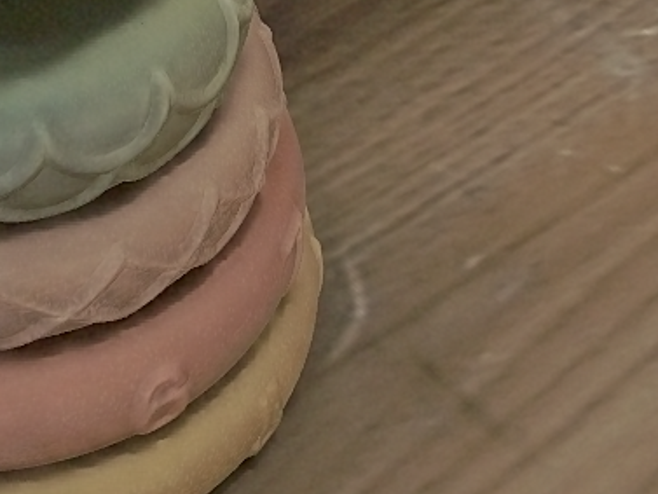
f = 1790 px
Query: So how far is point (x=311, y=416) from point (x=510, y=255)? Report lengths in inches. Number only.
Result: 1.7
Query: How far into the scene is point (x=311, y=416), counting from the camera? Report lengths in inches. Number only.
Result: 9.9
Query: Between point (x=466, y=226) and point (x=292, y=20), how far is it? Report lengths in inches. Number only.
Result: 2.1
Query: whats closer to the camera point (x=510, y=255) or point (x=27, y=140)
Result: point (x=27, y=140)
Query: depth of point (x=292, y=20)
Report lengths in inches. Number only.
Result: 12.1
